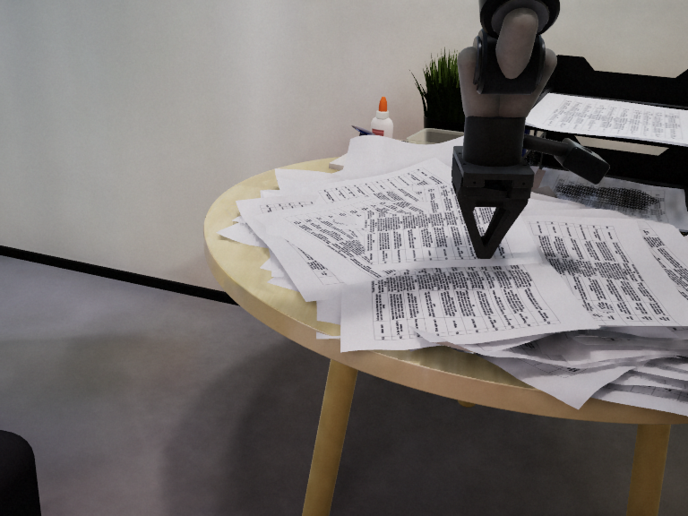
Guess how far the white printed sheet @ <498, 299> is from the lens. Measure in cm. Somewhere near 66.2 cm.
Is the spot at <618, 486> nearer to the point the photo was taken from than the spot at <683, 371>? No.
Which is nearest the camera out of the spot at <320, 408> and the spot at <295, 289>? The spot at <295, 289> is the nearer one.
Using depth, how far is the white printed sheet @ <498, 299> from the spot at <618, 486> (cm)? roughly 64.9 cm
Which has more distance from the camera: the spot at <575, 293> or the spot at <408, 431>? Probably the spot at <408, 431>.
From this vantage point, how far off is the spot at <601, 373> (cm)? The spot at <601, 373> sits about 56.7 cm away.
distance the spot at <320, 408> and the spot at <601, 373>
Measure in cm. It's about 77.8 cm.
